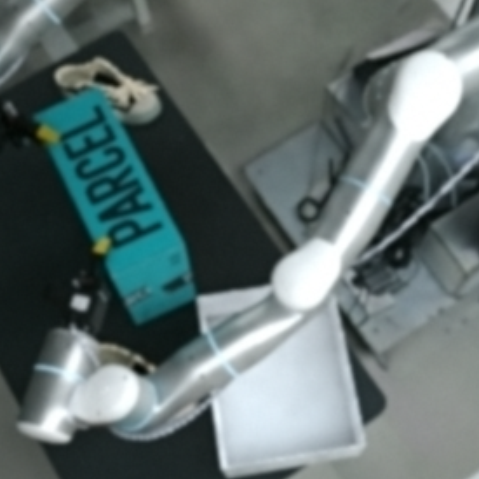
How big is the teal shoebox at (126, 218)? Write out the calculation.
Actual span ≈ 48.3 cm
Edges: (67, 101), (171, 307)
Span in pixels = sqrt((171 - 67)^2 + (307 - 101)^2) = 231 px
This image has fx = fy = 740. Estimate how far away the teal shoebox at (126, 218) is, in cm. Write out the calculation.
Distance from the camera = focal length * actual span / span in pixels = 740 * 48.3 / 231 = 154.7 cm
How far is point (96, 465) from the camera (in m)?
1.61
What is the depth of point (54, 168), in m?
1.83
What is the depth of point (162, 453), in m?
1.61
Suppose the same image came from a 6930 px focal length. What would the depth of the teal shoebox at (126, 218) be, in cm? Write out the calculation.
Distance from the camera = focal length * actual span / span in pixels = 6930 * 48.3 / 231 = 1449.0 cm
